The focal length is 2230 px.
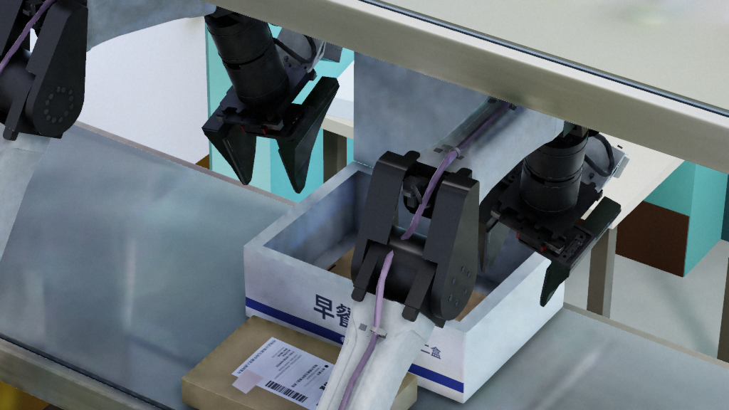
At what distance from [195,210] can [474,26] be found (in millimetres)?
813

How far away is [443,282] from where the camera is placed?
1876 millimetres

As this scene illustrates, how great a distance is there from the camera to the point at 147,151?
2.657m

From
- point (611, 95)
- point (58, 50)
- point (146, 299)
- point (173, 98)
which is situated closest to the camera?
point (611, 95)

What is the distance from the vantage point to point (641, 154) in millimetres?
3705

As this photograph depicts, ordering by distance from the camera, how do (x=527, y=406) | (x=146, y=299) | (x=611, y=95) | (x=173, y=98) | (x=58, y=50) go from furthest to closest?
(x=173, y=98), (x=146, y=299), (x=527, y=406), (x=58, y=50), (x=611, y=95)

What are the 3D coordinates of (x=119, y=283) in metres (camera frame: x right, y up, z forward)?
(-0.266, -0.086, 2.427)

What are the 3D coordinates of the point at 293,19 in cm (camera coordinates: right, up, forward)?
(-6.0, 15.7, 188.3)

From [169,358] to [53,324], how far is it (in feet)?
0.461

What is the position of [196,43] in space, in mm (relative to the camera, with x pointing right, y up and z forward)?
(-274, 263, 3627)

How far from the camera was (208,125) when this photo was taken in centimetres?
234.8

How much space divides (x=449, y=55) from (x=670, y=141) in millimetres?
201

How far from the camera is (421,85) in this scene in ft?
7.762

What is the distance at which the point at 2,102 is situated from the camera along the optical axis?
6.798 ft

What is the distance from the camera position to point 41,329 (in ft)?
7.724

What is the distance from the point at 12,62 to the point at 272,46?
1.048 feet

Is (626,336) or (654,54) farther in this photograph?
(626,336)

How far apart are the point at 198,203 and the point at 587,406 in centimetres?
56.0

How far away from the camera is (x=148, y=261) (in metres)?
2.463

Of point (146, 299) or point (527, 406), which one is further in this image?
point (146, 299)

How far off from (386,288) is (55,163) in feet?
2.719

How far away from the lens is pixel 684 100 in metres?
1.711

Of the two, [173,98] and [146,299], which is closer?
[146,299]
